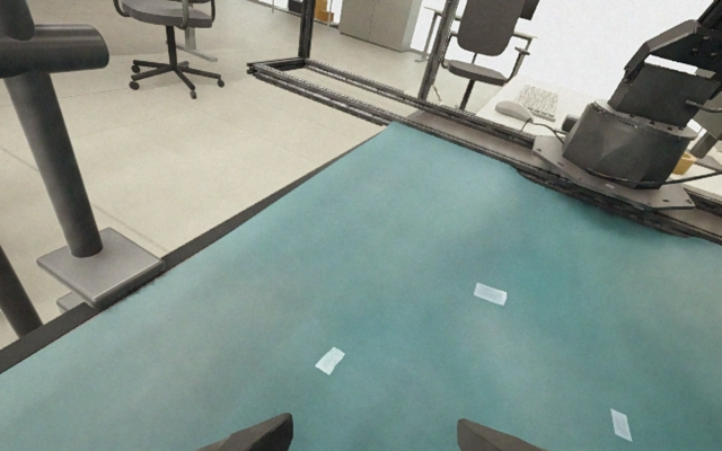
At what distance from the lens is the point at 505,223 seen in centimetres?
39.4

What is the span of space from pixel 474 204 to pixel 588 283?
142 mm

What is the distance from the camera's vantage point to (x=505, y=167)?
1.673ft

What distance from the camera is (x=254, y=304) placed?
23.5cm

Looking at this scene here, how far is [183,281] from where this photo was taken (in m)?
0.24

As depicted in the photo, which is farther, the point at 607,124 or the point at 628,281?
the point at 607,124

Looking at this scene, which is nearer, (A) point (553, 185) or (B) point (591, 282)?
(B) point (591, 282)

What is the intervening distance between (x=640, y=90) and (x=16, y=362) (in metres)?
0.62

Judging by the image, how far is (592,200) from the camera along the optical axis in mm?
485

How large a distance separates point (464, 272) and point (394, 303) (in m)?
0.08

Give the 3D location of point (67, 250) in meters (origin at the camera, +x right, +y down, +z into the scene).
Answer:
(-0.195, 0.017, 0.229)

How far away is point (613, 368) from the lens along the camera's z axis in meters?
0.26

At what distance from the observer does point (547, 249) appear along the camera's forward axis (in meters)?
0.37

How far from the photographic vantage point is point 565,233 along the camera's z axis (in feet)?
1.32

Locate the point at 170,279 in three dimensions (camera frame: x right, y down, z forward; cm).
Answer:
(-13.2, 3.7, 23.9)

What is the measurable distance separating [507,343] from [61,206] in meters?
0.30

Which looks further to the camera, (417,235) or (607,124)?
(607,124)
